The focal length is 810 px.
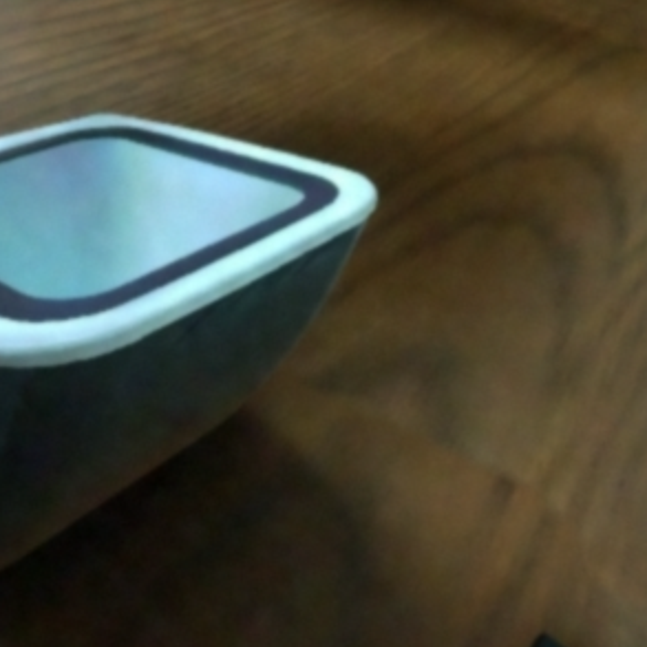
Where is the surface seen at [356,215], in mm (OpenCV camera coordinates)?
(6, -19, 144)

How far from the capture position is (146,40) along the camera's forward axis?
1.225 feet

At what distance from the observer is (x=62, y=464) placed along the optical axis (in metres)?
0.129

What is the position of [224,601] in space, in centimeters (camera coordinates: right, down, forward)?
(-2.3, 6.3, 18.5)

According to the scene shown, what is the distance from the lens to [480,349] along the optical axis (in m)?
0.271

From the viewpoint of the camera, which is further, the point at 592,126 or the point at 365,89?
the point at 592,126

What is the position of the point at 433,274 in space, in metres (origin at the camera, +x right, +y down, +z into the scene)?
(0.040, -0.018, 0.295)

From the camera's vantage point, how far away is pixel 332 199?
0.488ft

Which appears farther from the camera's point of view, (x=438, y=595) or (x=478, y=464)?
(x=478, y=464)

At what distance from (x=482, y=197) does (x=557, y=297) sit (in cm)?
6.2

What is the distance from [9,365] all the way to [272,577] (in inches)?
4.16

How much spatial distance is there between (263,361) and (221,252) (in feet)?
0.148

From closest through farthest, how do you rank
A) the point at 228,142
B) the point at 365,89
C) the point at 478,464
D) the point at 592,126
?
the point at 228,142 → the point at 478,464 → the point at 365,89 → the point at 592,126

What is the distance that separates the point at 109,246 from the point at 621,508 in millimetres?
160

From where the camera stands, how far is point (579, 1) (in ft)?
1.899

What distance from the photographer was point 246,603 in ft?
0.610

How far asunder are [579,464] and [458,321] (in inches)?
2.46

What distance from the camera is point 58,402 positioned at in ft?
0.374

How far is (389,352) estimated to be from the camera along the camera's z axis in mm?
259

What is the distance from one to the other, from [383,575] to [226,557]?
39 millimetres

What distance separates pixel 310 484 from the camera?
21.4 cm

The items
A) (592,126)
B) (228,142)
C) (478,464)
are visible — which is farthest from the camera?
(592,126)
